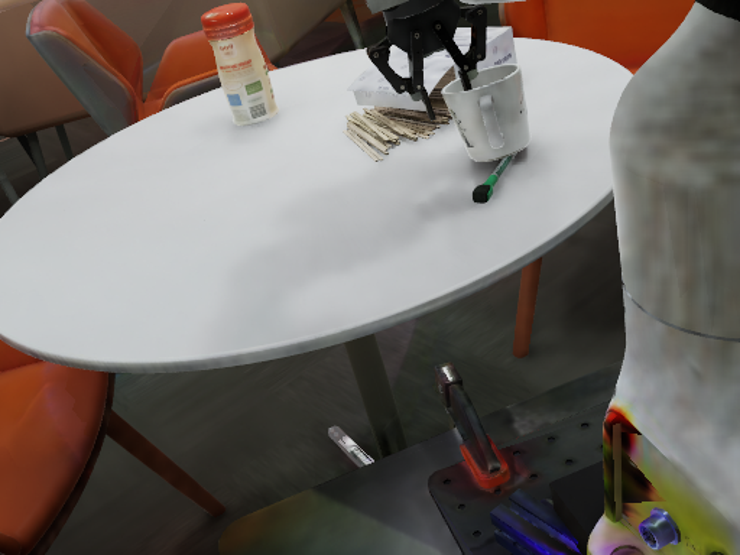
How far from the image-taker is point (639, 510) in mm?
415

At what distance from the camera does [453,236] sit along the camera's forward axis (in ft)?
2.901

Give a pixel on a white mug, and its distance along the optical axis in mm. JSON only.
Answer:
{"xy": [484, 125], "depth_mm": 970}

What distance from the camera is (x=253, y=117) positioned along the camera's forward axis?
4.354 feet

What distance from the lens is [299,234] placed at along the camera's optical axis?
97.0 cm

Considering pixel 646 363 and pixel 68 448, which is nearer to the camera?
pixel 646 363

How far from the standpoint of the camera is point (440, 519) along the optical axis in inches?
21.74

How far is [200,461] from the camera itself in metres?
1.855

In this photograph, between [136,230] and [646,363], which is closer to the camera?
[646,363]

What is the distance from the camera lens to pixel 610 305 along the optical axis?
198.6cm

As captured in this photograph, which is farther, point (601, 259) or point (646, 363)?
point (601, 259)

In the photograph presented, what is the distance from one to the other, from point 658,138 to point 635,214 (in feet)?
0.117

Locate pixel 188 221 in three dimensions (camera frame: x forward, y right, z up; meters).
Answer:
(1.075, -0.227, 0.070)

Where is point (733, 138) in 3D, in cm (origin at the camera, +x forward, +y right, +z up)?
(29.8, 12.6, 4.8)

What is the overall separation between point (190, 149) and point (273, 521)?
83.1 cm

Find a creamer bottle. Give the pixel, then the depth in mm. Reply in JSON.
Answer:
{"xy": [240, 58], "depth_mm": 1281}

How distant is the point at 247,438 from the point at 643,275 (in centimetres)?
161.6

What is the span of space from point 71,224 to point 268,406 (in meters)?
0.903

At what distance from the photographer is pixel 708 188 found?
307 millimetres
